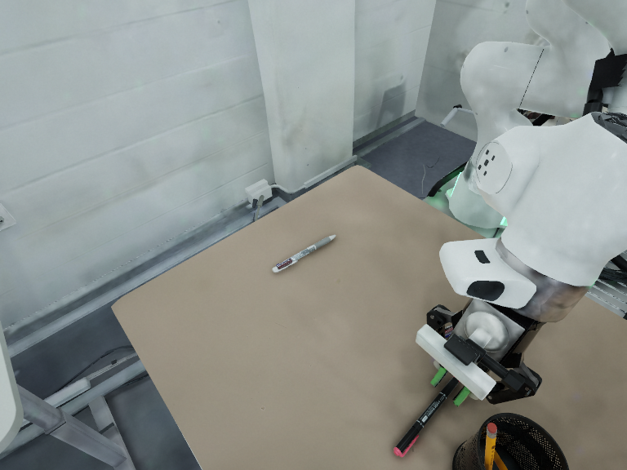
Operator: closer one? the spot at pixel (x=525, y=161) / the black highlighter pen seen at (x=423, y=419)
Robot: the spot at pixel (x=525, y=161)
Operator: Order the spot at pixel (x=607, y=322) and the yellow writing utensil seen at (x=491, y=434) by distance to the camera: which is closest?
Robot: the yellow writing utensil seen at (x=491, y=434)
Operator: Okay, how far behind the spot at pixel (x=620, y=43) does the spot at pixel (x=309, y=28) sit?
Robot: ~1.211 m
